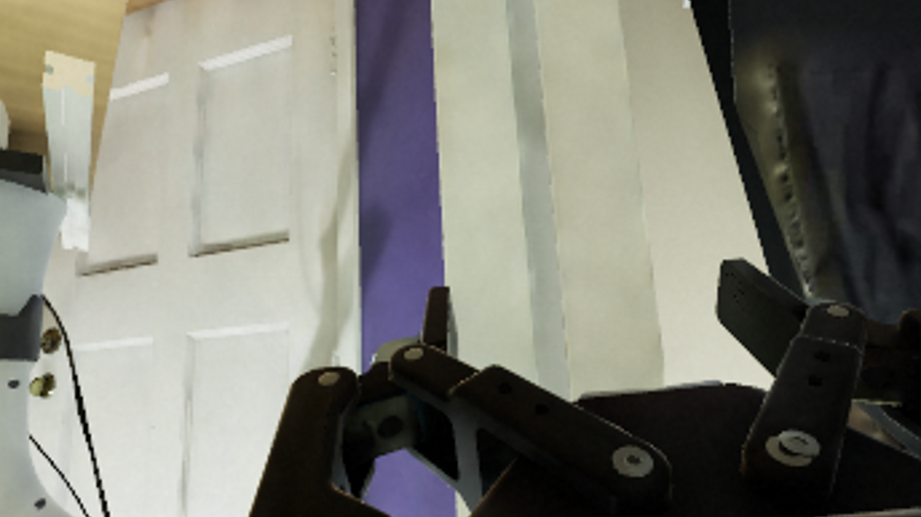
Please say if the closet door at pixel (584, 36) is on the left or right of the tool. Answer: Right.
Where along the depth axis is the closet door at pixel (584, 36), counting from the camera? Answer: Roughly 20.9cm.
